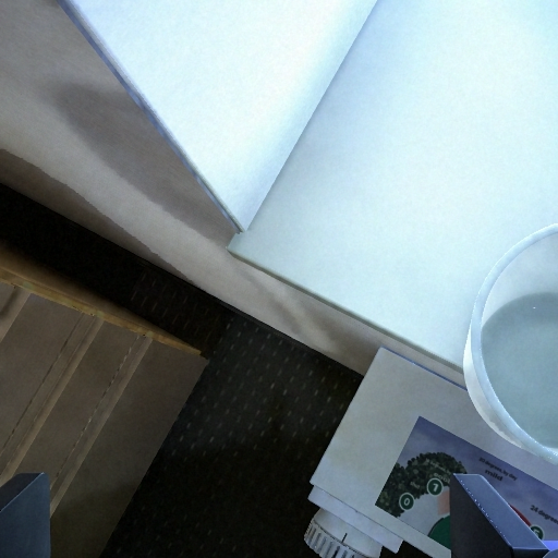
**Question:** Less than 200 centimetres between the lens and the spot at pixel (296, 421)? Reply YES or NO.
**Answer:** YES

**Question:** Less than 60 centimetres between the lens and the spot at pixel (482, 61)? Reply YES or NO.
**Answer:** YES

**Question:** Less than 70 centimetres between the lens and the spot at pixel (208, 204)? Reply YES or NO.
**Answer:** YES

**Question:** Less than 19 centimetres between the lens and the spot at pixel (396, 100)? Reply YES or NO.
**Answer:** NO

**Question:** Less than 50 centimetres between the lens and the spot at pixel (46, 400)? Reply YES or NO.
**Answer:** NO

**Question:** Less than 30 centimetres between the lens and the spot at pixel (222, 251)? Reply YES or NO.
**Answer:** NO

